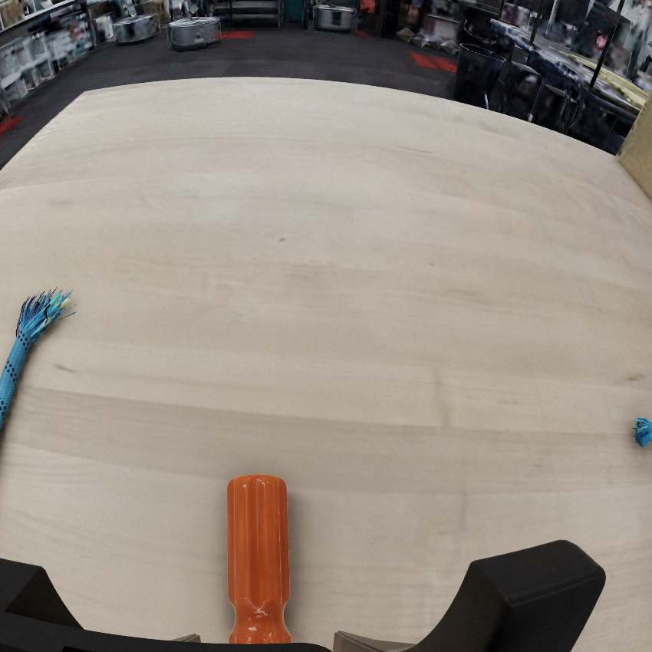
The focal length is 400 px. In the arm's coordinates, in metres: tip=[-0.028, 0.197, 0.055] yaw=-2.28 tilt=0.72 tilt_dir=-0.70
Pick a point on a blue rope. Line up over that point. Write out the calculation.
Blue rope: at (40, 314)
Going straight down, the gripper lands at: (268, 636)
Gap right in the picture ≈ -0.166 m
Gap up in the picture ≈ 0.196 m
Picture right, in the arm's axes = (cos(yaw), sin(yaw)) = (cos(-2.28), sin(-2.28)) = (-0.651, -0.759)
Picture up, in the arm's axes = (-sin(yaw), cos(yaw)) = (0.759, -0.651)
Move = gap right · picture right + gap up · picture up = -0.166 · (-0.651, -0.759) + 0.196 · (0.759, -0.651) = (0.257, -0.002) m
New position = tip + move = (-0.028, 0.197) + (0.257, -0.002) = (0.229, 0.195) m
Distance to move = √(0.257² + (-0.002)²) = 0.257 m
Lined up already (within 0.02 m)? 0.257 ≥ 0.02, so no
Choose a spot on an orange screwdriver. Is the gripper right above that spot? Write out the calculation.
Orange screwdriver: at (257, 507)
Going straight down, the gripper lands at: (268, 636)
Gap right in the picture ≈ -0.004 m
Gap up in the picture ≈ 0.060 m
Picture right, in the arm's axes = (cos(yaw), sin(yaw)) = (cos(-2.28), sin(-2.28)) = (-0.651, -0.759)
Picture up, in the arm's axes = (-sin(yaw), cos(yaw)) = (0.759, -0.651)
Move = gap right · picture right + gap up · picture up = -0.004 · (-0.651, -0.759) + 0.060 · (0.759, -0.651) = (0.048, -0.036) m
New position = tip + move = (-0.028, 0.197) + (0.048, -0.036) = (0.020, 0.161) m
Distance to move = √(0.048² + (-0.036)²) = 0.060 m
Lined up (within 0.02 m)? 0.060 ≥ 0.02, so no
